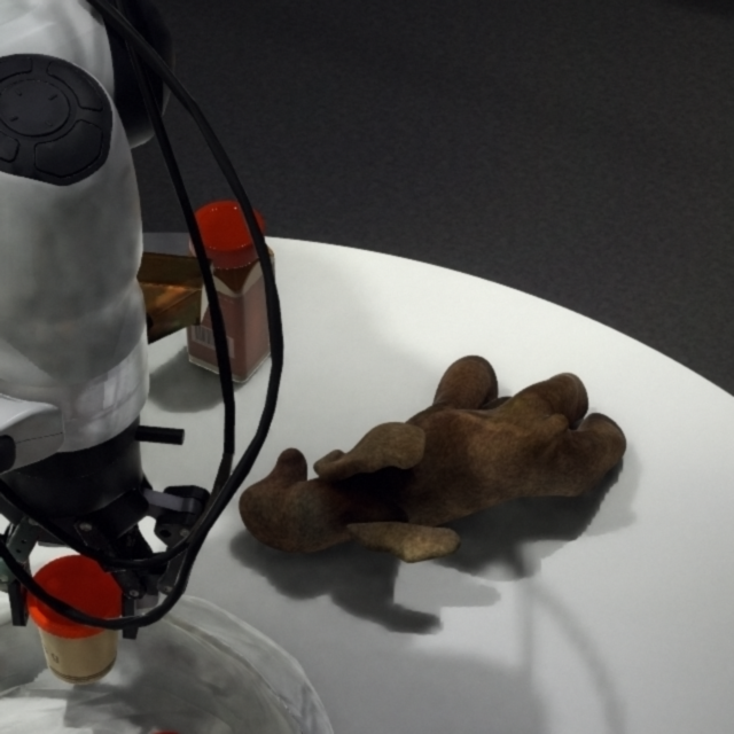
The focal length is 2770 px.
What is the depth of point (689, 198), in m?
2.86
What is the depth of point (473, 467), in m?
1.56
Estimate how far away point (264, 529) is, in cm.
157.4
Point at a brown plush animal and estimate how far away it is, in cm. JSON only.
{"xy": [414, 475], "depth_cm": 156.6}
